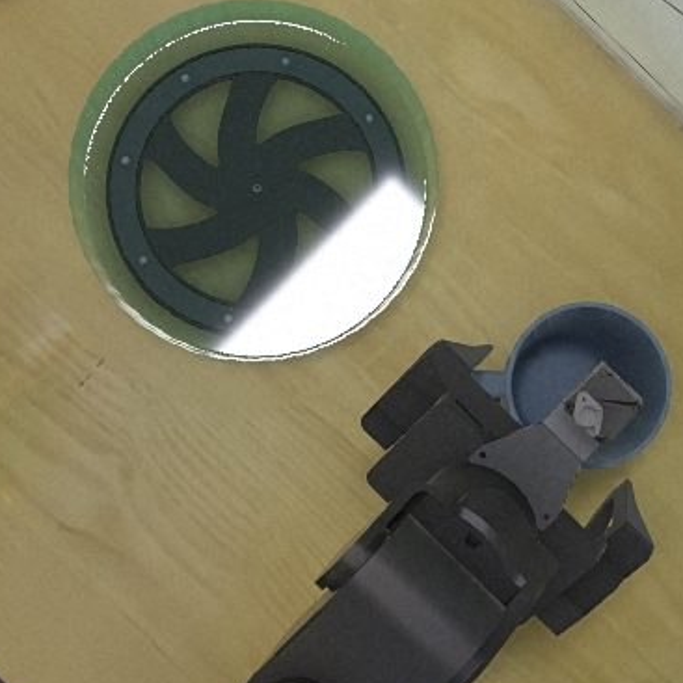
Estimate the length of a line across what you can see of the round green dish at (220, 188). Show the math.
Physical size ≈ 21.1 cm
Edge pixels: (68, 179), (439, 179)
Size in pixels = 439 - 68 = 371 px
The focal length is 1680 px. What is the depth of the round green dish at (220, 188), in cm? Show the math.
Depth = focal length * physical size / size in pixels = 1680 * 21.1 / 371 = 95.5 cm
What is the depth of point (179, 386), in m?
0.965
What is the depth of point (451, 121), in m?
0.999
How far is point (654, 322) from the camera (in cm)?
99.4
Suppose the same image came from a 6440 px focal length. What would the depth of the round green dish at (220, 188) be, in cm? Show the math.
Depth = focal length * physical size / size in pixels = 6440 * 21.1 / 371 = 366.3 cm
